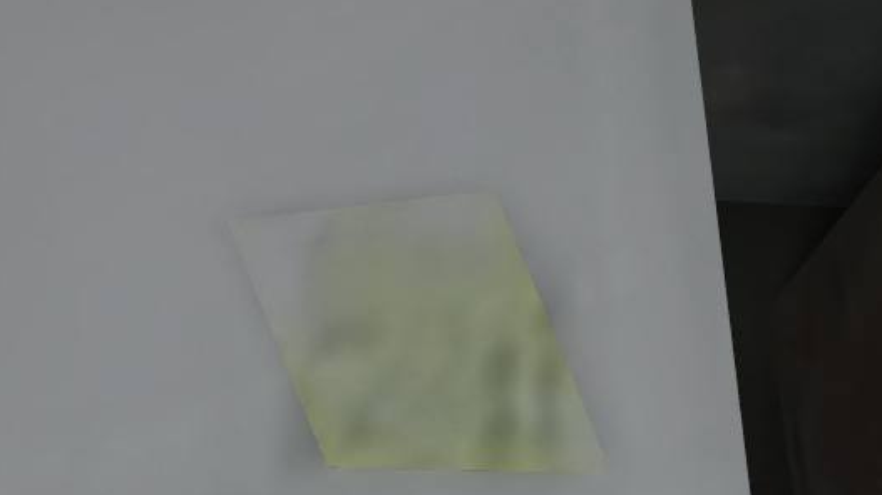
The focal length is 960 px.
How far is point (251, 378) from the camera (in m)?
0.257
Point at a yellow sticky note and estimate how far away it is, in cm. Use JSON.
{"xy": [451, 388], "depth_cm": 25.7}
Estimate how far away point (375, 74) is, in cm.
30.8
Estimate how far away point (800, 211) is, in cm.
119.6
